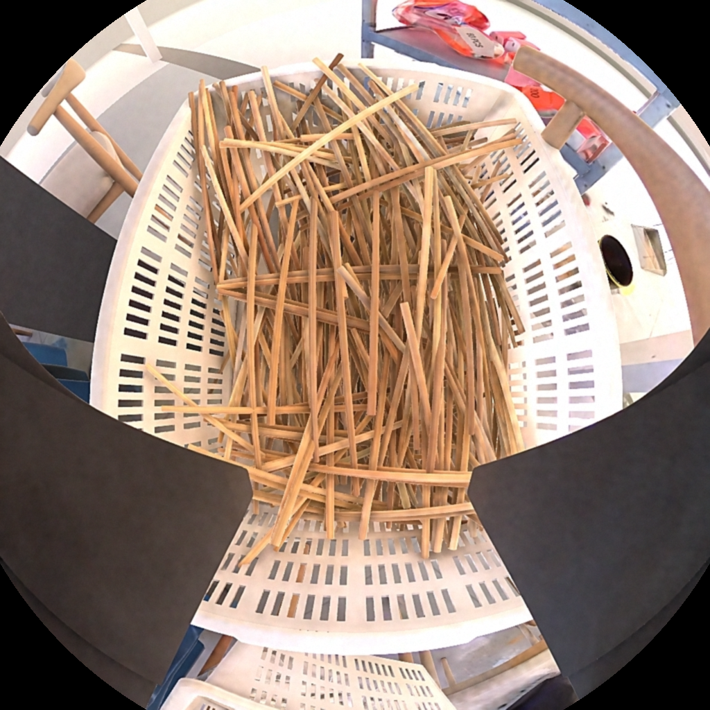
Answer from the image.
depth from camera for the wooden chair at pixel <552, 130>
It's 159 mm away.
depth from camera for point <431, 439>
It's 222 mm away.
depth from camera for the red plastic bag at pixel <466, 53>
It's 470 mm away.
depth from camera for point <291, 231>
It's 241 mm away.
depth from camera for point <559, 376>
It's 196 mm away.
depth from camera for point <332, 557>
It's 215 mm away.
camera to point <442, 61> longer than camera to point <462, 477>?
yes
